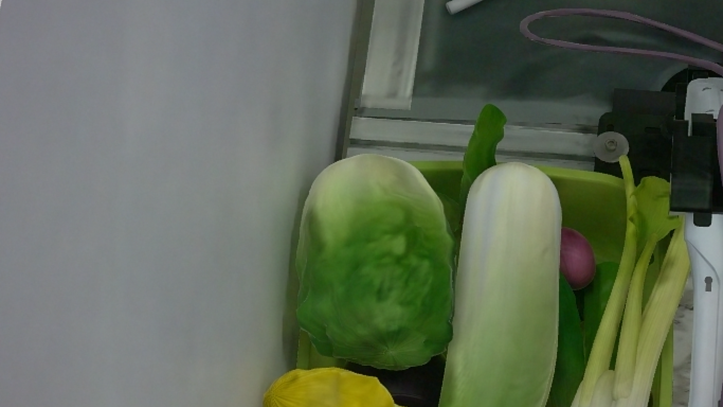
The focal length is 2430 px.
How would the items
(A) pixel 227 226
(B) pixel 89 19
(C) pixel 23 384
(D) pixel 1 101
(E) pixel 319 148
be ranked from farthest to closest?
(E) pixel 319 148
(A) pixel 227 226
(B) pixel 89 19
(C) pixel 23 384
(D) pixel 1 101

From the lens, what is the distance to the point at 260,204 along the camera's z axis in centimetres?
164.7

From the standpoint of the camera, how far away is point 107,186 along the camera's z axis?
116.5cm

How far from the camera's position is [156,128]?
4.193 feet

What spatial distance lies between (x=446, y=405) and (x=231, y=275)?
0.848ft

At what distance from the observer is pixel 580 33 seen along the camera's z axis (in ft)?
6.73

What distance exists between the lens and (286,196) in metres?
1.76

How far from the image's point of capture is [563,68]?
2033 mm

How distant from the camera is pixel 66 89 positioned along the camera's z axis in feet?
3.50

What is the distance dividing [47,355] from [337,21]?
977 millimetres

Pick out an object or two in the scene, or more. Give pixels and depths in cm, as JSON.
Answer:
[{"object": "celery", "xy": [647, 208], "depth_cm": 184.6}]

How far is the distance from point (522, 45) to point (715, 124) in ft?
1.55

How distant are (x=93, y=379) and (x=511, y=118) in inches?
35.36

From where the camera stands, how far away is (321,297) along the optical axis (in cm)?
174.2

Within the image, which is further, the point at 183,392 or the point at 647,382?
the point at 647,382

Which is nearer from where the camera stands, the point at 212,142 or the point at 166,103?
the point at 166,103

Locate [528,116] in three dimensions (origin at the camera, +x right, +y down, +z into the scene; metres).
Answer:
(0.138, -0.072, 2.010)

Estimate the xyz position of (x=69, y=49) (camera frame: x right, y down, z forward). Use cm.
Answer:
(-12.8, -6.8, 106.7)
